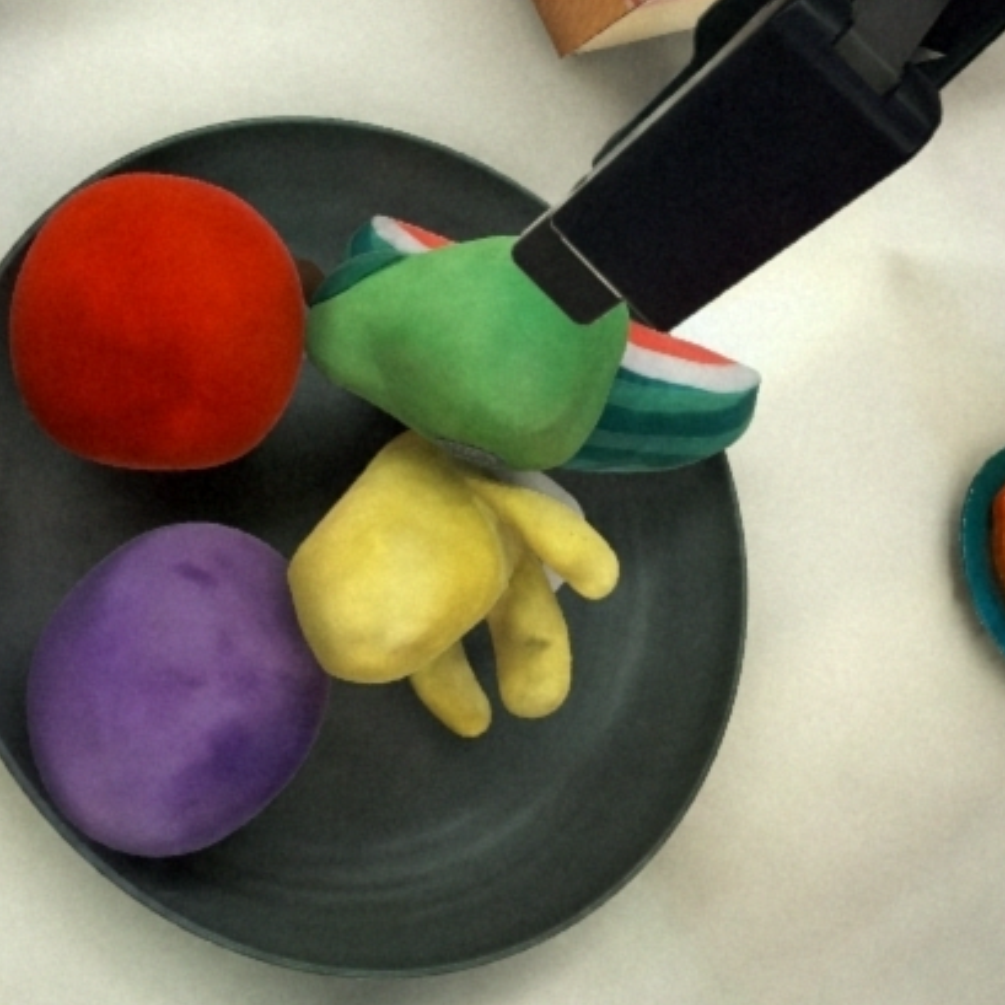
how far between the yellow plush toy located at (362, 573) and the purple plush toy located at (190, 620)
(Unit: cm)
4.3 cm
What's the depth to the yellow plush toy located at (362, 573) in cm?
38.5 cm
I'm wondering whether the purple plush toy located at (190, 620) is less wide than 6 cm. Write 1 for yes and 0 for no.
0
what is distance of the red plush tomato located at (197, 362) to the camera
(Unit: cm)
39.9 cm
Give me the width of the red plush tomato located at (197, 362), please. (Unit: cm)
7.7 cm
